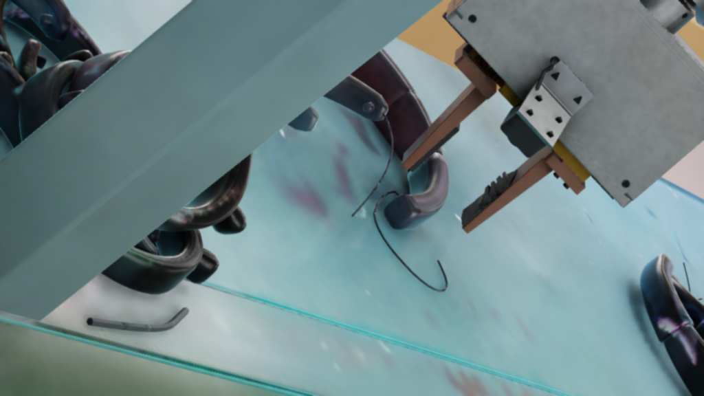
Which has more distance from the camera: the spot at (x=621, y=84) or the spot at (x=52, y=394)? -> the spot at (x=621, y=84)
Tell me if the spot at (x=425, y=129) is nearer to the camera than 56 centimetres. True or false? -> false
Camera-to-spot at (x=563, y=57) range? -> about 127 centimetres
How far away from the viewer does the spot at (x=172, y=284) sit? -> about 98 centimetres
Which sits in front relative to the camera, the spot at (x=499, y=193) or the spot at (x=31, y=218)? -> the spot at (x=31, y=218)
